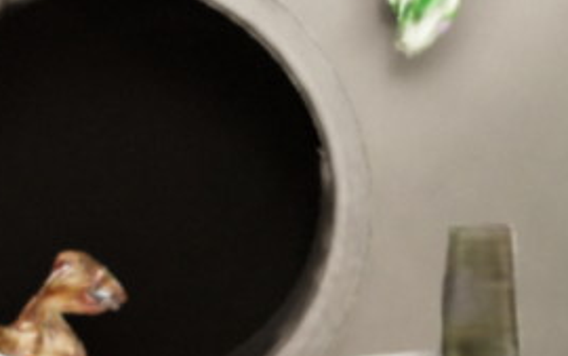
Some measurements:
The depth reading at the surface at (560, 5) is 9.9 inches.
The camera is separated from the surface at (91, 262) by 9.7 inches.
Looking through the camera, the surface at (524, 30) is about 9.9 inches away.
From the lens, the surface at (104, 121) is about 11.1 inches away.
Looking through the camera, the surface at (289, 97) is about 11.2 inches away.
